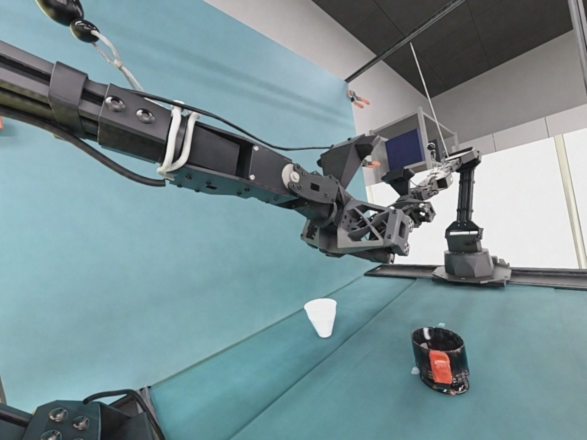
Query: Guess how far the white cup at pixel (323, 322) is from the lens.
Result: 510 mm
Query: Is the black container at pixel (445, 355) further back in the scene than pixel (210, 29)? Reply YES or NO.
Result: NO
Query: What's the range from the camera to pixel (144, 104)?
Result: 134 mm
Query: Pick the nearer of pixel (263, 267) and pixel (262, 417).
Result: Pixel (262, 417)
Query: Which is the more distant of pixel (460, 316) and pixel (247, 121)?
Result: Pixel (247, 121)
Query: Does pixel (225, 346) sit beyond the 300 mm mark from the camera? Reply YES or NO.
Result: YES
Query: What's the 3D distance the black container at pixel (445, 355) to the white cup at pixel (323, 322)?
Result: 259 mm
